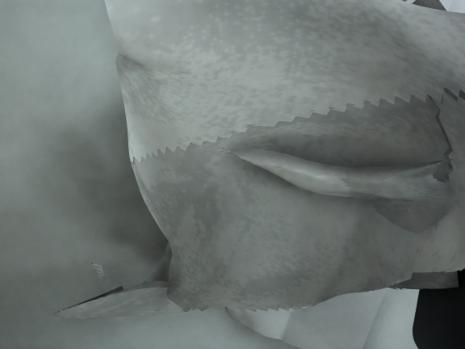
> Pixel column 92, row 292 is the target. How far do I shift sideways and vertically to align?
left: 1.7 in, down: 2.4 in
> Pixel column 61, row 110 is the target. How far do I shift sideways and vertically to align?
left: 1.9 in, up: 0.6 in
> Does the extended centerline of the gripper come within 0.5 in of pixel column 148, row 215? (yes/no)
no
> Distance the end effector must still advance to draw even with pixel column 61, row 110?
3.0 in
> 4 in forward along the gripper axis — would that still leave it short of pixel column 92, row 292? (yes/no)
no
